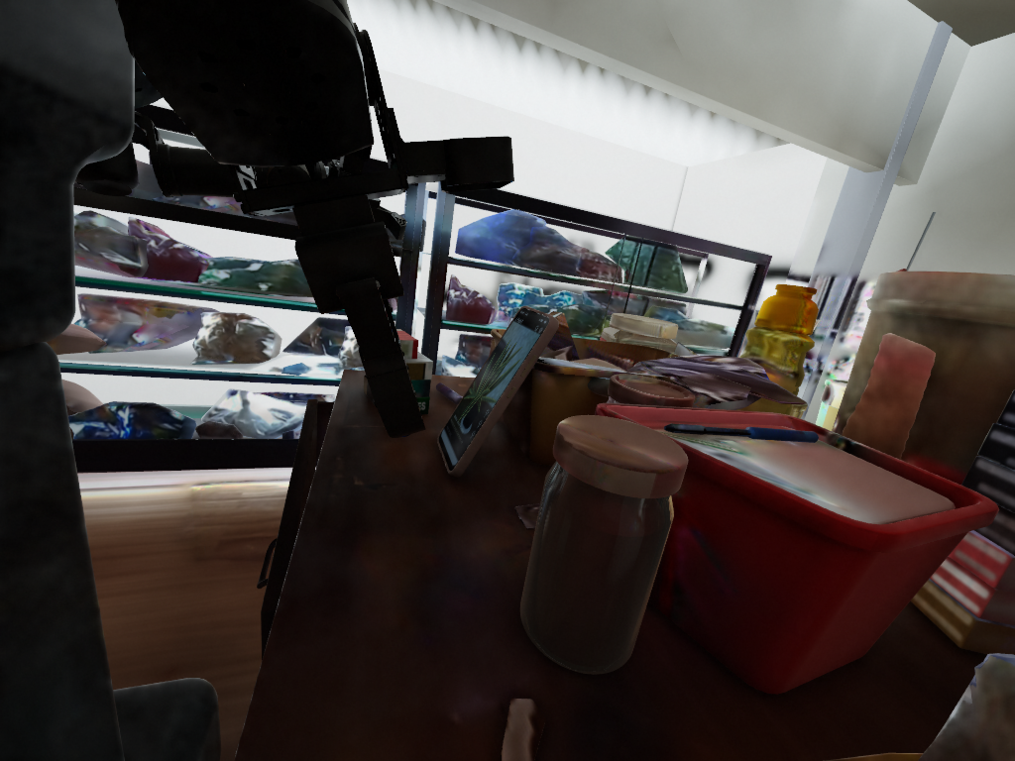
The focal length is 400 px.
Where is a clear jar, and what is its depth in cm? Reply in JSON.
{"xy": [570, 554], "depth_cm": 18.2}
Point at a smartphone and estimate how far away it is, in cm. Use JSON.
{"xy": [526, 333], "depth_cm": 36.3}
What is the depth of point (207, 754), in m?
0.599
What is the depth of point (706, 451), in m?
0.225
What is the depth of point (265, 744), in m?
0.152
